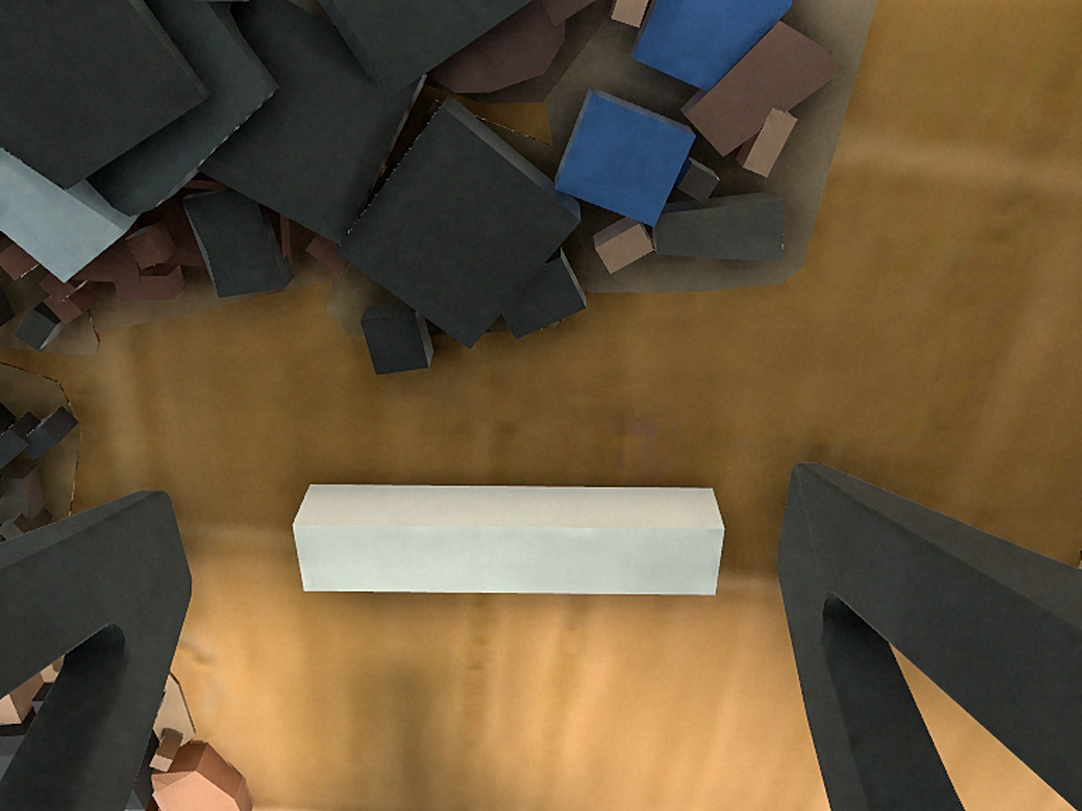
What's the biggest dimension of the long white brick @ (555, 561), in mm? -> 49 millimeters
Give me the width of the long white brick @ (555, 561), please. Give it in mm. -> 13 millimeters
